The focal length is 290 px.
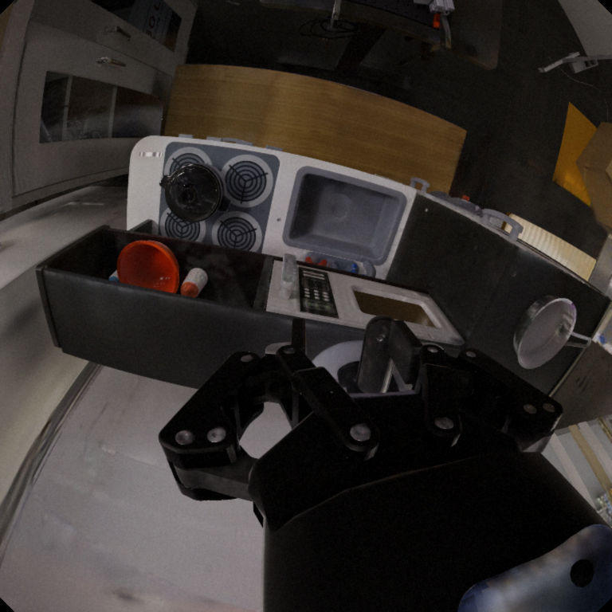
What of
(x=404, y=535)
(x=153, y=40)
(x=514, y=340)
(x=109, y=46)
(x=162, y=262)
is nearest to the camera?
(x=404, y=535)

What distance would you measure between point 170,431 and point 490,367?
0.123 meters

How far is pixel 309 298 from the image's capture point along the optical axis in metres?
0.365

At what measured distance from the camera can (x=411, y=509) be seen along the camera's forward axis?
0.032 metres

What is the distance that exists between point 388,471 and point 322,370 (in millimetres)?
43

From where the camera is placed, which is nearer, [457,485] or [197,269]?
[457,485]

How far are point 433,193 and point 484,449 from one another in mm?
814

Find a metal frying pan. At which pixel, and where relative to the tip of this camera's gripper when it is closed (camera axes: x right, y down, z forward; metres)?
(550,315), offset (0.339, -0.001, 0.154)

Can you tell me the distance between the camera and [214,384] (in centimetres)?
9.6

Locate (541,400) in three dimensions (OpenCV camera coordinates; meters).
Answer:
(0.088, 0.035, 0.080)

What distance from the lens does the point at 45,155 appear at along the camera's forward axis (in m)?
0.456

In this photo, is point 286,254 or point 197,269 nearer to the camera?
point 286,254

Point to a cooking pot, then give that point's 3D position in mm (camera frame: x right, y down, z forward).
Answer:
(224,209), at (-165, -195, 551)

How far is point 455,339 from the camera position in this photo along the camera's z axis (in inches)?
14.43

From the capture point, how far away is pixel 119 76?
0.616m

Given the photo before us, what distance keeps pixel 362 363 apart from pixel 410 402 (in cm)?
14.8

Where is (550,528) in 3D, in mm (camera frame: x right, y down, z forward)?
(31, 28, 19)

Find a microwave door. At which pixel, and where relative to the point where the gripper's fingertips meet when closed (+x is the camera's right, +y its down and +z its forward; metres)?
[305,295], offset (-0.024, -0.030, 0.198)

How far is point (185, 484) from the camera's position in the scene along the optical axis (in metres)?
0.071

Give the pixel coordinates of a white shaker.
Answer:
(190, 288)

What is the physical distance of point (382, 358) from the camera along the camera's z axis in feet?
0.721
